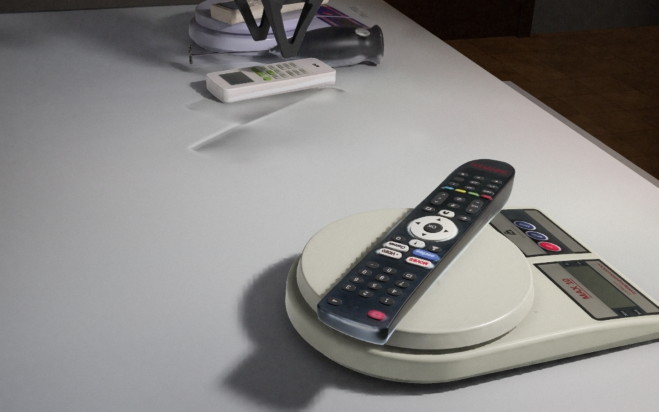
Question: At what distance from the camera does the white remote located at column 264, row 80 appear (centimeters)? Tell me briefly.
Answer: I'd say 87.1 centimeters.

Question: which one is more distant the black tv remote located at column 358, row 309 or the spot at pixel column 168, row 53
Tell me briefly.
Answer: Looks like the spot at pixel column 168, row 53.

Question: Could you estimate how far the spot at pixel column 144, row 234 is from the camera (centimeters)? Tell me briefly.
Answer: I'd say 61.0 centimeters.

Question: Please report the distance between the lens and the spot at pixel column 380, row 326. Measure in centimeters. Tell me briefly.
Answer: Roughly 42.9 centimeters.

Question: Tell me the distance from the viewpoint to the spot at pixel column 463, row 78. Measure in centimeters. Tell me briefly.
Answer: 94.6 centimeters, roughly.

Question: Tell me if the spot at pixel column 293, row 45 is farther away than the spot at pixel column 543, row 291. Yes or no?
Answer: Yes

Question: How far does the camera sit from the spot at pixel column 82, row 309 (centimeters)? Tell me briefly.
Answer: 52.4 centimeters.

